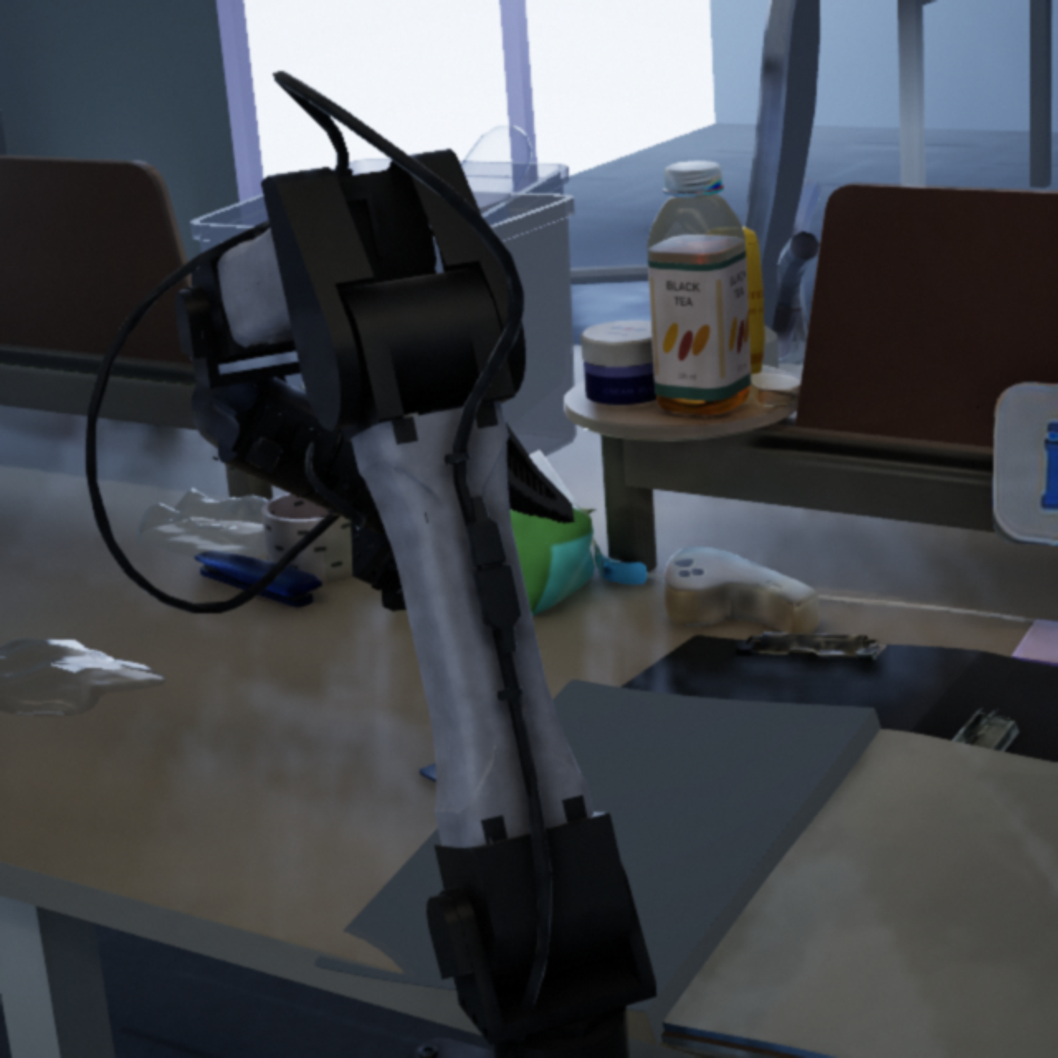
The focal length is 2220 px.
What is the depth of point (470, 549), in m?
0.990
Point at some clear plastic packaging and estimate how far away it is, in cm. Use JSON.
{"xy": [65, 690], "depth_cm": 158.1}
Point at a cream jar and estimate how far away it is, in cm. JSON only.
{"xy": [604, 379], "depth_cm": 166.8}
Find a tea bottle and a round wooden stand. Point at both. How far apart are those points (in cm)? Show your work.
Tea bottle: pixel (695, 333), depth ~ 160.4 cm
Round wooden stand: pixel (743, 419), depth ~ 162.1 cm
Offset across the image ~ 7.1 cm
Depth offset = 162.1 - 160.4 = 1.7 cm
Total distance = sqrt(offset across the image**2 + depth offset**2) = sqrt(7.1**2 + 1.7**2) = 7.3 cm
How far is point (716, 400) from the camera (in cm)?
161.8
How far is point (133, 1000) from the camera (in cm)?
264.9
